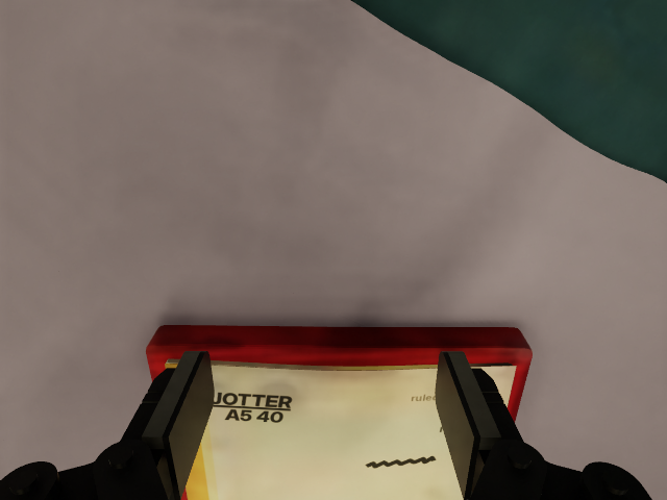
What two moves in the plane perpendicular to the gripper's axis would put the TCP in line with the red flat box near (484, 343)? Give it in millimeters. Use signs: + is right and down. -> [+66, +16]
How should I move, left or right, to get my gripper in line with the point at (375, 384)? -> right
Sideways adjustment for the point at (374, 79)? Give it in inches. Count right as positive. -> +0.7
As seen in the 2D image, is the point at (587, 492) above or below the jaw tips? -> below
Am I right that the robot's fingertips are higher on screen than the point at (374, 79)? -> nope
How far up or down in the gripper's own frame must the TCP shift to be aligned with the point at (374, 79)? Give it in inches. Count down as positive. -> -3.4
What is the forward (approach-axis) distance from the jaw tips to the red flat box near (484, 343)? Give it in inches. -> 1.5
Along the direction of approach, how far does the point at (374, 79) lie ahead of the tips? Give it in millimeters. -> 46
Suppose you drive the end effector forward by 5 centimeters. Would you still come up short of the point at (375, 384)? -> nope
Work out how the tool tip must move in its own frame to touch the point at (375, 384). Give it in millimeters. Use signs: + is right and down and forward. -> [+21, +33, +32]
